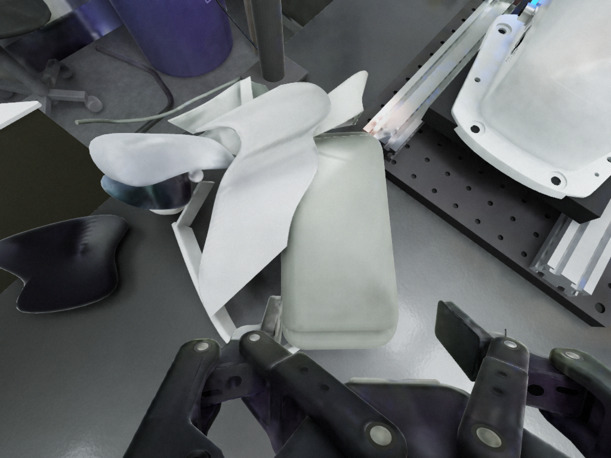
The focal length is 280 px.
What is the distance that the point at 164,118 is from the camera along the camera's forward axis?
1283 mm

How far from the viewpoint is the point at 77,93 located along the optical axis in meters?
1.20

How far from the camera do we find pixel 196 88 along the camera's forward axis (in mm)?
1337

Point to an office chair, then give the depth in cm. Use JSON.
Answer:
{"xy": [46, 87], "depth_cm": 116.3}

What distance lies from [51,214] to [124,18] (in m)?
1.02

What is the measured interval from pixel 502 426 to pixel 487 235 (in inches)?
9.44

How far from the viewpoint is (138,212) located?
282 millimetres

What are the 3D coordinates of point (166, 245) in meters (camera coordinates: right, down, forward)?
(-0.136, 0.017, 0.272)

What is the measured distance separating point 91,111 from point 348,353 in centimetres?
157.0

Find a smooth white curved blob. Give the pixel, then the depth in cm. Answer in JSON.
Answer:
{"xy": [133, 170], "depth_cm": 15.6}

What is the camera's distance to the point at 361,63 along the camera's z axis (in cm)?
34.5

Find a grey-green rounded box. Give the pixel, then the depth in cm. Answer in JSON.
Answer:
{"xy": [333, 206], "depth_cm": 20.0}

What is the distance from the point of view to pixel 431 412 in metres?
0.08

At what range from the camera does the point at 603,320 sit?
244 mm

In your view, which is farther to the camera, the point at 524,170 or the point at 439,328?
the point at 524,170

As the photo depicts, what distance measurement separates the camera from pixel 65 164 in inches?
20.03

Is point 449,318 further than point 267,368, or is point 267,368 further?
point 449,318

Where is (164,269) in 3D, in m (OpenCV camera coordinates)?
(-0.134, 0.039, 0.265)

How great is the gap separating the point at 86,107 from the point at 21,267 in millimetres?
1446

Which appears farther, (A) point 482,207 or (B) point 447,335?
(A) point 482,207
